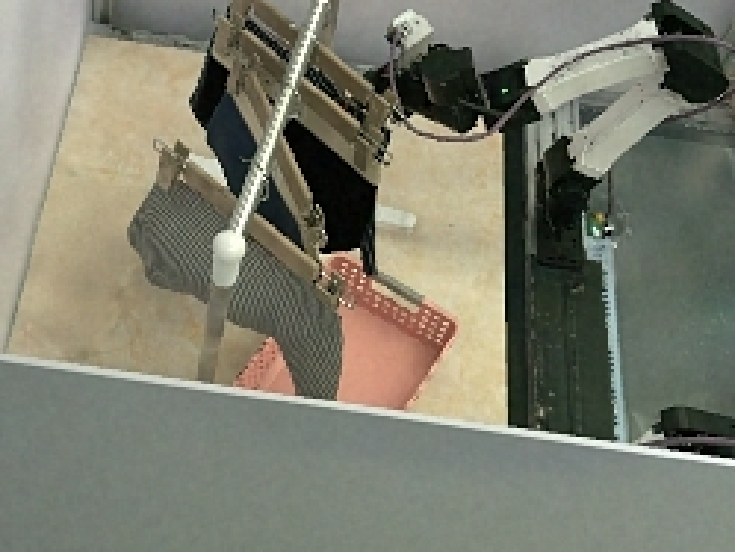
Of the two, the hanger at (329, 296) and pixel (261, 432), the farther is the hanger at (329, 296).
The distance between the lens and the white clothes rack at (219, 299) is 123 cm.
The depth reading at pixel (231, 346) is 175 cm.
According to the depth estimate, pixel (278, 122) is 128 cm from the camera.
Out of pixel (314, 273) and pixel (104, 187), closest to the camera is pixel (314, 273).
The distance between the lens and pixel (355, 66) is 216 cm.
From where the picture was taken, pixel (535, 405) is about 179 cm away.
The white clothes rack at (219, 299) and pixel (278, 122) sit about 20 cm from each other.
